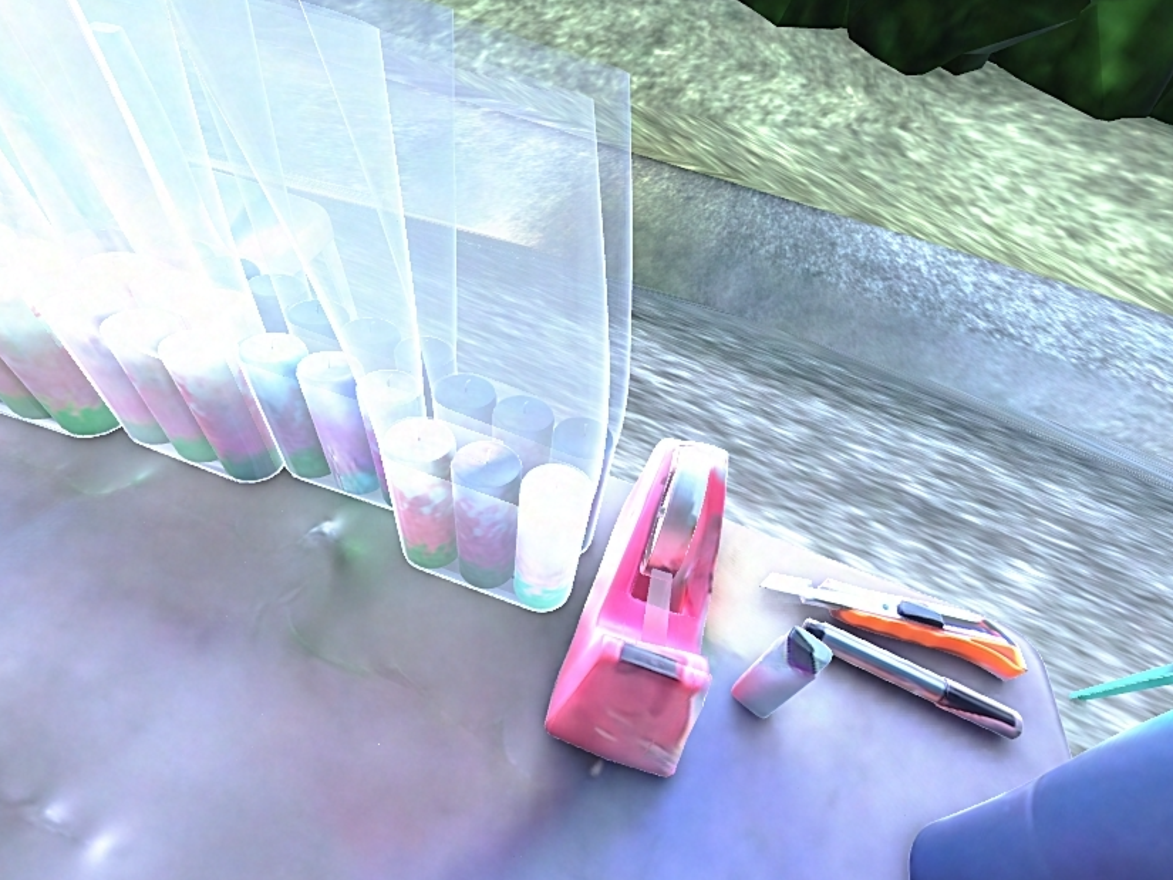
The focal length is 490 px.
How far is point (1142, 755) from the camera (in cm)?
17.6
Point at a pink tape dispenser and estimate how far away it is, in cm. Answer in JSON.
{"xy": [623, 631], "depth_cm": 25.5}
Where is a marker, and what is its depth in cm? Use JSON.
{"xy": [877, 667], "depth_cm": 32.7}
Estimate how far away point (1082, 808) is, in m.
0.188
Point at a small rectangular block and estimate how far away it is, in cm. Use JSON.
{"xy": [779, 677], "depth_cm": 26.9}
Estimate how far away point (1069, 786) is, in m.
0.198
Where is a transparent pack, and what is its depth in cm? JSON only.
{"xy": [43, 184], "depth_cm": 21.9}
